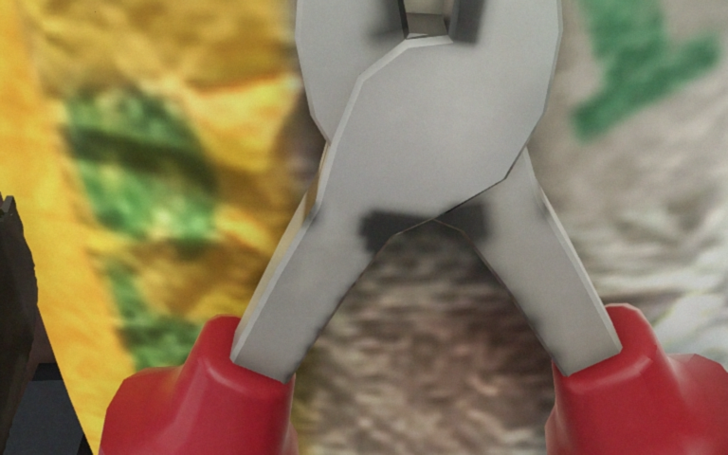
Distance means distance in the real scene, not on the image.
Pixel column 445, row 242 and pixel column 273, row 192 are two centimetres apart.
From the lens, pixel column 587, row 258 is about twelve centimetres away.
In the real scene, pixel column 680, row 330 and pixel column 587, row 258 are separated by two centimetres, point to point.
Pixel column 167, row 360 and pixel column 156, row 256 sit about two centimetres from each other.
Measured from the camera, pixel column 273, row 192 is eleven centimetres away.
In this image, the depth of pixel column 156, row 256 is roughly twelve centimetres.
In terms of distance to the camera, between pixel column 167, row 360 and pixel column 253, row 179 the larger belongs to pixel column 167, row 360.
